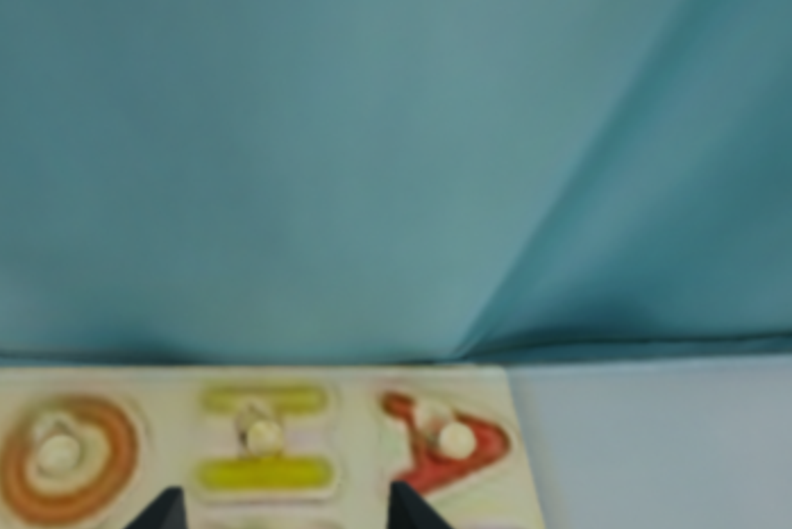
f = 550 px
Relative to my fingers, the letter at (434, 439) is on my right.
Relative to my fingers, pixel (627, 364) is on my right.
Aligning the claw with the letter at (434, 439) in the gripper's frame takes 42 mm to the right and 24 mm down.
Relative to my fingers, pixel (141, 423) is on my left.
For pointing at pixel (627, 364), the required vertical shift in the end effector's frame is down.
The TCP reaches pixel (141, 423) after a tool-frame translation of 44 mm to the left, 17 mm down and 54 mm forward.
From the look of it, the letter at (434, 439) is 164 mm from the camera.
